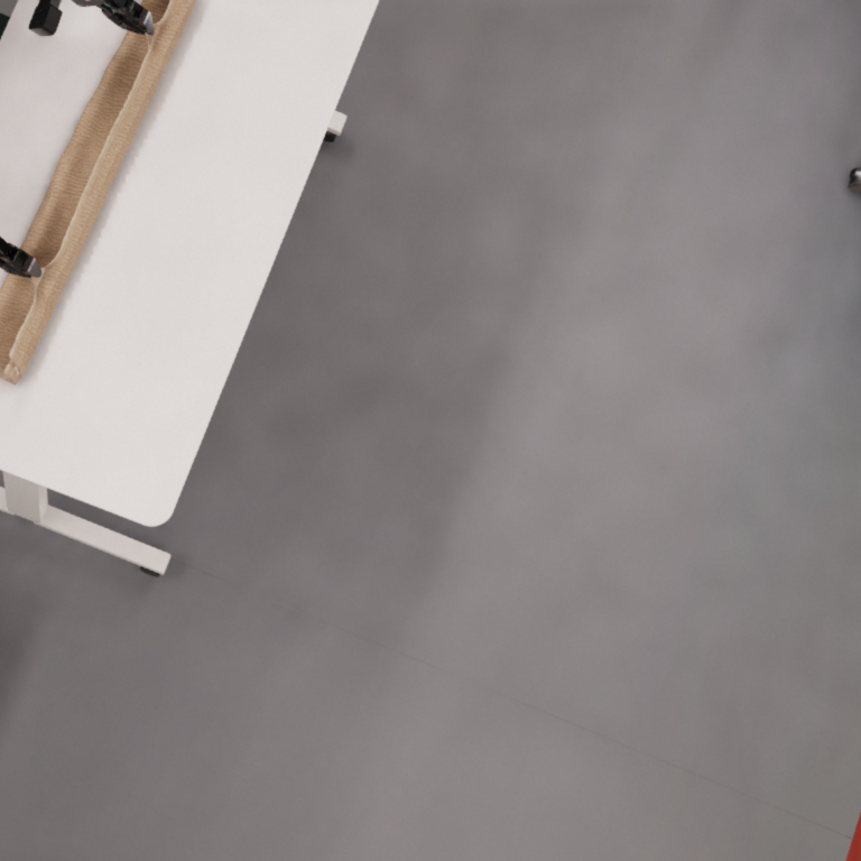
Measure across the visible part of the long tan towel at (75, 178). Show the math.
True span ≈ 10.2 cm
Opposite edges: (55, 169), (107, 193)
Span in pixels = √((107 - 55)² + (193 - 169)²) = 57 px
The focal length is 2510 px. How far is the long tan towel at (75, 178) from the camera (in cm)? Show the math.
Distance = focal length × true span / span in pixels = 2510 × 10.2 / 57 = 449.2 cm
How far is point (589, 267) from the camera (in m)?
5.400
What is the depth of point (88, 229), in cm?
439.5
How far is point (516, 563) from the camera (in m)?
5.215
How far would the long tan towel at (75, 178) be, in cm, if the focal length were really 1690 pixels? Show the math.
Distance = focal length × true span / span in pixels = 1690 × 10.2 / 57 = 302.4 cm
